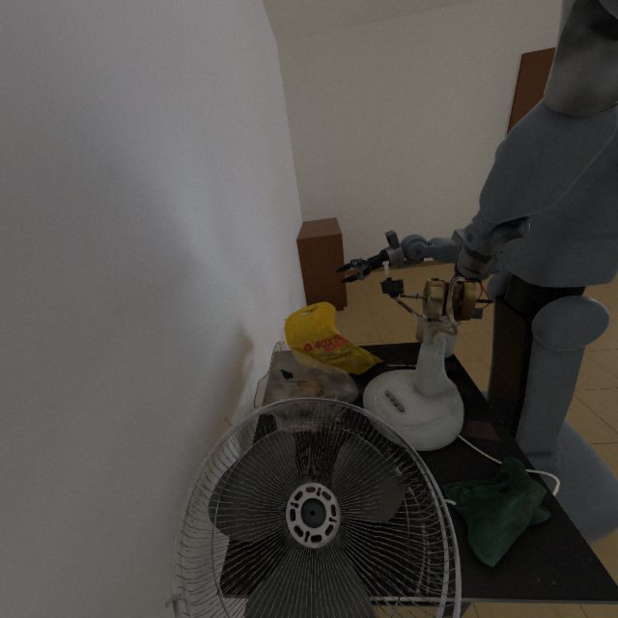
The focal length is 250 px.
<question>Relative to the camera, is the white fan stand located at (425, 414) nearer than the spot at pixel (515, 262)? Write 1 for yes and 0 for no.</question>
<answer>1</answer>
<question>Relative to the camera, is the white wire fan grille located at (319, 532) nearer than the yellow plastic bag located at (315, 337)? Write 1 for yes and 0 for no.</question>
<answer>1</answer>
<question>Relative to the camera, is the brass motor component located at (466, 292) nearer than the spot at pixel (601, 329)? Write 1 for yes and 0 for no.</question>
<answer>1</answer>
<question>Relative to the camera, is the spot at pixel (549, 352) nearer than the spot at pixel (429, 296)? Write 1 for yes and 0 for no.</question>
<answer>0</answer>
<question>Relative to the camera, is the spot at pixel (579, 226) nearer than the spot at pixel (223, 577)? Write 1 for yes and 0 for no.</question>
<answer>0</answer>
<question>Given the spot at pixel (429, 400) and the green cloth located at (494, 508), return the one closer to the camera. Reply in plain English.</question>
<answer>Should be the green cloth located at (494, 508).</answer>
